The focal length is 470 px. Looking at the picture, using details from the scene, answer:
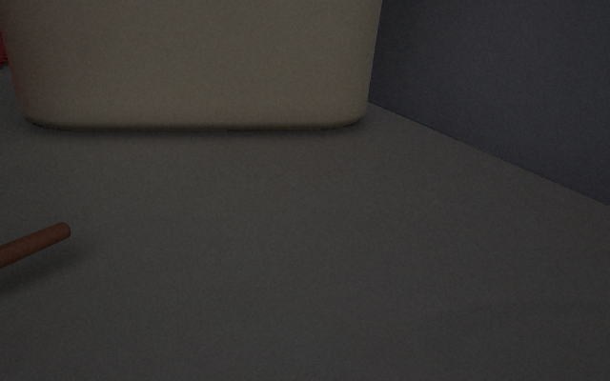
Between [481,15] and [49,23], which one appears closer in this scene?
[49,23]

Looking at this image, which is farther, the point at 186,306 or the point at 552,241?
the point at 552,241

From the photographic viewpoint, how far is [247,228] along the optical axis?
180mm

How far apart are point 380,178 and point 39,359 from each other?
16.6 centimetres

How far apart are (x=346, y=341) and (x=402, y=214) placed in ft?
0.277

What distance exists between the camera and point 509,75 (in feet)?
0.866

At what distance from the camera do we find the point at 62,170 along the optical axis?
221mm

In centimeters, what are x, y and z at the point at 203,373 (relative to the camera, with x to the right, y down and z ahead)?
(-2.4, 4.4, 11.2)

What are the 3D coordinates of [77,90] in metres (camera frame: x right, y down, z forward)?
(-0.127, -0.056, 0.261)

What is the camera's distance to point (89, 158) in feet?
0.780

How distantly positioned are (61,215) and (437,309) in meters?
0.142

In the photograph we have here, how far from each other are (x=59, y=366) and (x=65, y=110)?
193 millimetres

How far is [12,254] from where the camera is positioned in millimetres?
123

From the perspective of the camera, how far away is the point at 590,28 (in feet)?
0.720

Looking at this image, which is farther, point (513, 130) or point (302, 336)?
point (513, 130)

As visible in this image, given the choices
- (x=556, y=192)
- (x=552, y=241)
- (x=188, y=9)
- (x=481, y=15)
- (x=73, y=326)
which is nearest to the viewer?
(x=73, y=326)

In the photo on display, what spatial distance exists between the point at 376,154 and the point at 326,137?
3.9 centimetres

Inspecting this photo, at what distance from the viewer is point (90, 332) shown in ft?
0.404

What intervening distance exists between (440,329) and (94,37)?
8.91 inches

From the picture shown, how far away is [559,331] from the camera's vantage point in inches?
5.28

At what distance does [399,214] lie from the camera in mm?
198

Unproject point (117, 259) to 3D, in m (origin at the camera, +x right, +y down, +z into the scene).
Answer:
(-0.062, 0.023, 0.155)

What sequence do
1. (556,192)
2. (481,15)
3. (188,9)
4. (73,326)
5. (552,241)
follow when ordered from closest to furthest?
(73,326)
(552,241)
(556,192)
(188,9)
(481,15)
